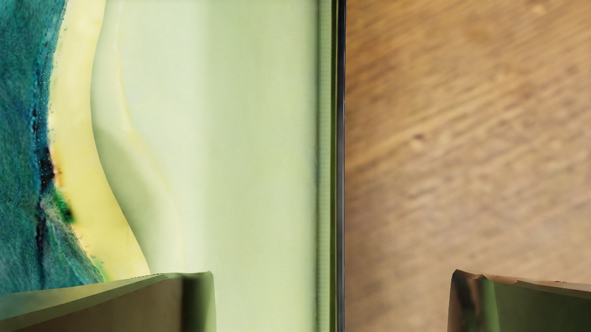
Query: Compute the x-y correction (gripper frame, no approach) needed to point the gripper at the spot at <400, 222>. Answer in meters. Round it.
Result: right by 0.02 meters, down by 0.01 meters
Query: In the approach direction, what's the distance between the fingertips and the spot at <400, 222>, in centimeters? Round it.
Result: 8 centimeters
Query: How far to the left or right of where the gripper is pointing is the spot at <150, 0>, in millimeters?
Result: left by 45 millimeters
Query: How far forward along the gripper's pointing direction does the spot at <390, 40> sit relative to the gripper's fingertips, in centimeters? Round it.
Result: 9 centimeters
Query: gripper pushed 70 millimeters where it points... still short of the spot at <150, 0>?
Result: yep
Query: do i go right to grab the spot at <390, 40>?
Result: yep
